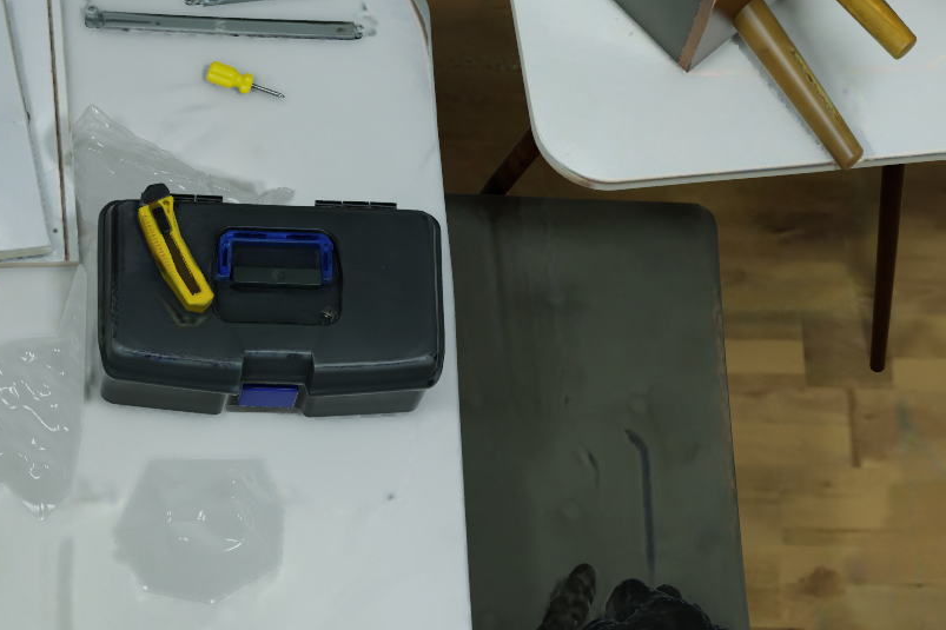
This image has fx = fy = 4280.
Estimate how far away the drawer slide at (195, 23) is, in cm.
475.6
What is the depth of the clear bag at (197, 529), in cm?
450.5
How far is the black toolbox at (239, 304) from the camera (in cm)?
447.7
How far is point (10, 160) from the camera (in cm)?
457.9
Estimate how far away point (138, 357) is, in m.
4.415
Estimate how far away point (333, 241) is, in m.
4.500
